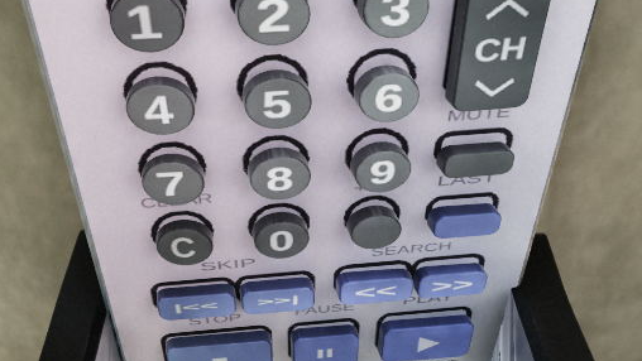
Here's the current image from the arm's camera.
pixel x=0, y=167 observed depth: 12 cm
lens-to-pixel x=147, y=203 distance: 8 cm
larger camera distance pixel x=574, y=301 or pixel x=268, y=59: Pixel x=574, y=301
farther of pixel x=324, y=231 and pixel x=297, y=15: Pixel x=324, y=231
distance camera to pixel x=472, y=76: 7 cm
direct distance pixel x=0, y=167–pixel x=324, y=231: 6 cm
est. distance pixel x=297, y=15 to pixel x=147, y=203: 3 cm
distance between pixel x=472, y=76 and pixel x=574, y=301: 8 cm
